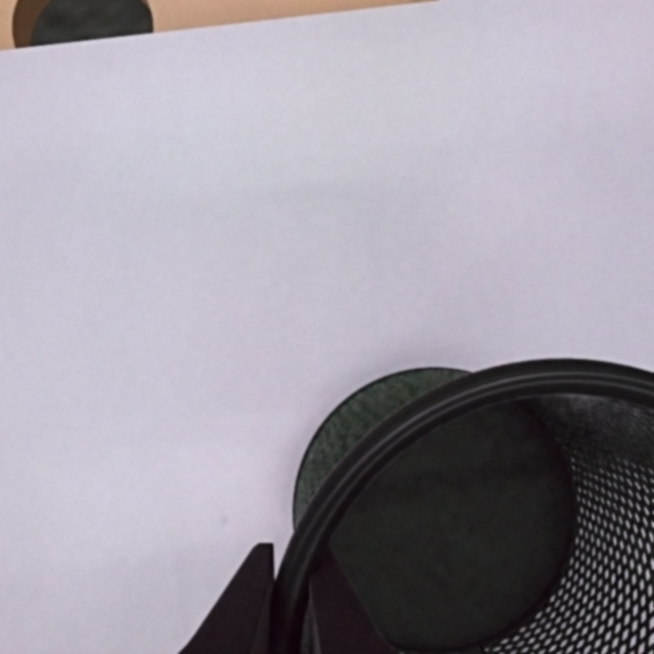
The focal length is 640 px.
What's nearer the camera in this picture, pixel [614, 436] or the black mesh cup seen at [405, 516]?
(A) pixel [614, 436]
(B) the black mesh cup seen at [405, 516]
A
What is the depth value of pixel [438, 275]?
(A) 37 centimetres
(B) 66 centimetres
(C) 21 centimetres
C
Pixel [483, 381] or pixel [614, 355]: which one is nearer the camera?
(A) pixel [614, 355]
(B) pixel [483, 381]
B
Camera distance of pixel [321, 186]?
(A) 21 centimetres
(B) 33 centimetres
(C) 82 centimetres
(D) 52 centimetres
A
Can you tell me whether pixel [9, 356] or pixel [291, 608] is closer to the camera?
(A) pixel [9, 356]
(B) pixel [291, 608]
B
How far off is the black mesh cup seen at [405, 516] from pixel [614, 436]?
(A) 15 centimetres
(B) 10 centimetres
(C) 22 centimetres
(D) 7 centimetres
D
